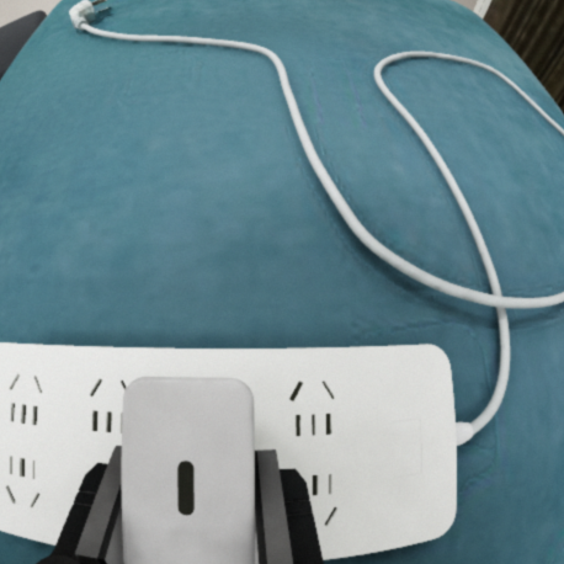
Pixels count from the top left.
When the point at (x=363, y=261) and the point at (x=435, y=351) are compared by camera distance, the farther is the point at (x=363, y=261).
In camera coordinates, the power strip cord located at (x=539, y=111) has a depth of 32 cm.
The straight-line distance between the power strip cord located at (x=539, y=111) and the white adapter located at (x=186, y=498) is 50 cm.
